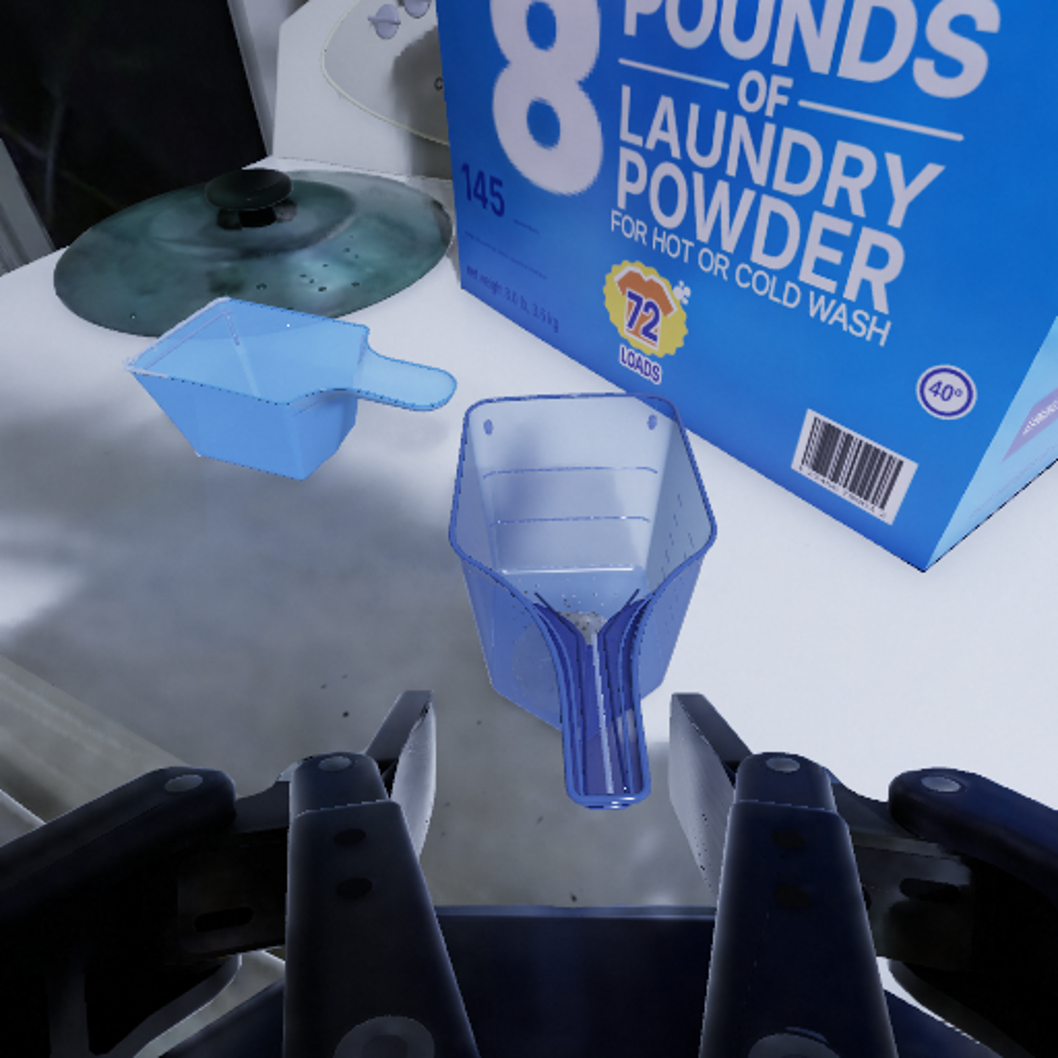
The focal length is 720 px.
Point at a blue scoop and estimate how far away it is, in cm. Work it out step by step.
Pixel: (308, 364)
Edges: (269, 473), (301, 312)
Size in pixels = sqrt((301 - 269)**2 + (473 - 312)**2) = 164 px
Physical size ~ 7.0 cm
Depth = focal length * physical size / size in pixels = 720 * 7.0 / 164 = 30.7 cm
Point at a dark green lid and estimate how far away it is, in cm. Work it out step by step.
Pixel: (133, 273)
Edges: (54, 270), (452, 224)
Size in pixels = sqrt((452 - 54)**2 + (270 - 224)**2) = 401 px
Physical size ~ 23.9 cm
Depth = focal length * physical size / size in pixels = 720 * 23.9 / 401 = 42.9 cm
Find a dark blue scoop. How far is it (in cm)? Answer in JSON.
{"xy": [534, 511], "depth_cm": 24.1}
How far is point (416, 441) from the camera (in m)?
0.310
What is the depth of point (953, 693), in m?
0.216
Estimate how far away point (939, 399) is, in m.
0.216
